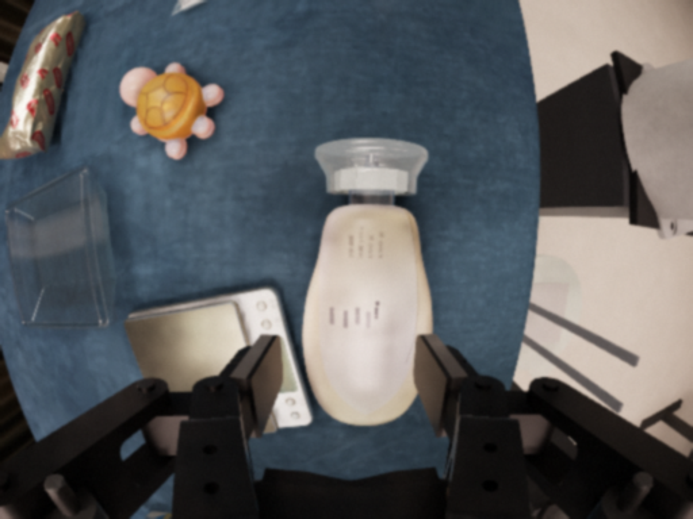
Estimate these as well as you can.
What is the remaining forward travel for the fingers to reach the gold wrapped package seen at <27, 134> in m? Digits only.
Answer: 0.041
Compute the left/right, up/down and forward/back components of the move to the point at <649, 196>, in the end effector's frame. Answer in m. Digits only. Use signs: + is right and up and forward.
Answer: (0.271, 0.086, 0.073)
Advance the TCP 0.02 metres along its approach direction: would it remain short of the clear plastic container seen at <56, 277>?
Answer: yes
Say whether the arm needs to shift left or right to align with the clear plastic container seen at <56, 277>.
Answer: left
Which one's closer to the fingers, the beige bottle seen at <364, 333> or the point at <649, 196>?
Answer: beige bottle seen at <364, 333>
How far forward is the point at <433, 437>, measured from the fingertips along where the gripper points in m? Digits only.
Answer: 0.080
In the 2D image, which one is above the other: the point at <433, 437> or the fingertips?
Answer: the fingertips
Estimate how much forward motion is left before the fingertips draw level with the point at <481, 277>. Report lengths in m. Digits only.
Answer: 0.081
